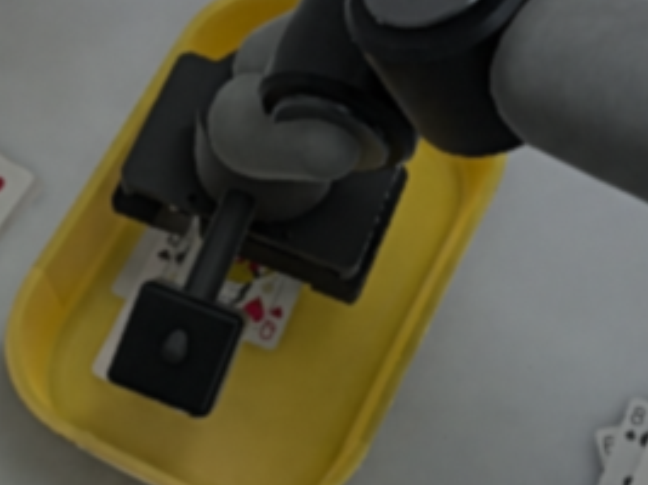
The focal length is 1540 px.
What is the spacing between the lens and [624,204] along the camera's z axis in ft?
2.487

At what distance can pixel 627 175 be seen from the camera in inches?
16.55

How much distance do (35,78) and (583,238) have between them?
27.8 centimetres

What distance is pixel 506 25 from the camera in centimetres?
44.6

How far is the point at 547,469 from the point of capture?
0.704 metres

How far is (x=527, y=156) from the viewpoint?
2.504 ft

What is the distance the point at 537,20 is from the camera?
1.437 feet

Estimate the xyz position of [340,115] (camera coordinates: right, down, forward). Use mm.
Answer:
(6, -42, 505)

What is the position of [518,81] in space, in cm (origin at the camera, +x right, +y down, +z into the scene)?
(5.6, -4.7, 43.9)

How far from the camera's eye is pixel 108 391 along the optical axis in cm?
69.7

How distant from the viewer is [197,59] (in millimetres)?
640

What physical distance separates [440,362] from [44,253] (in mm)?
190

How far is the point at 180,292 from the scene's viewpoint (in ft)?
1.914

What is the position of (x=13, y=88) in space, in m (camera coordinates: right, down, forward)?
(-0.149, -0.074, 0.752)
